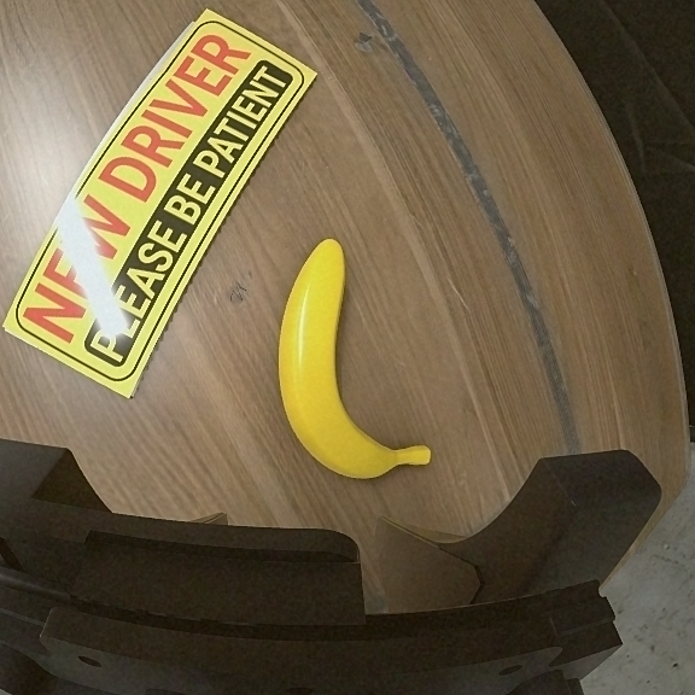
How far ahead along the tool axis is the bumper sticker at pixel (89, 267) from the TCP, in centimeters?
12.9
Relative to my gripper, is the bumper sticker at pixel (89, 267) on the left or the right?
left
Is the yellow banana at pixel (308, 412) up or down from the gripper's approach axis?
down
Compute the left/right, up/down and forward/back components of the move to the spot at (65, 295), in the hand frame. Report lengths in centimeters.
left 15.1, up 5.4 and forward 11.8
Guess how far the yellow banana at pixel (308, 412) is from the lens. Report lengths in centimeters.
24.5
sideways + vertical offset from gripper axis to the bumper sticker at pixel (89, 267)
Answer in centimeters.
left 13.6 and up 6.9
